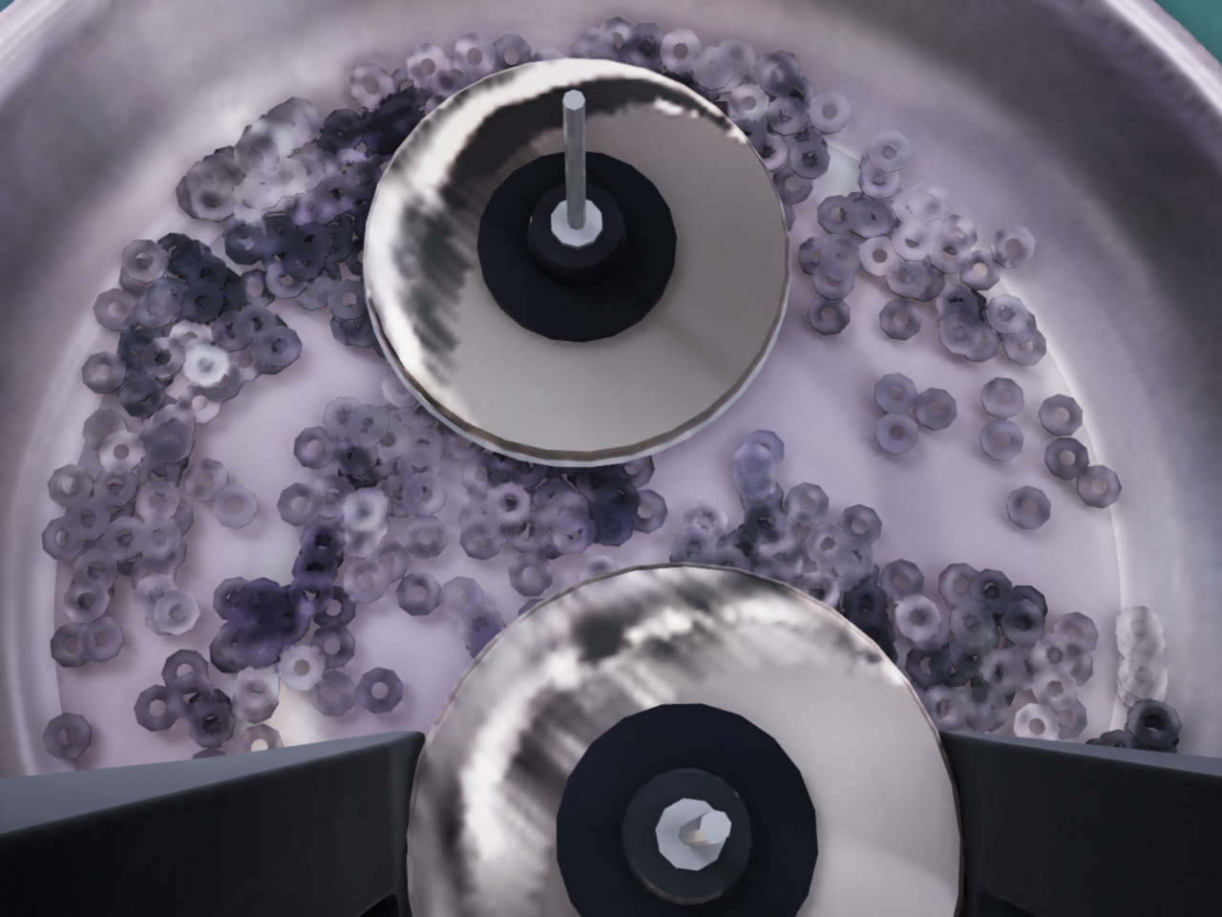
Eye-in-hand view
the shiny metal disc at x=505, y=292 real width (cm): 3.9
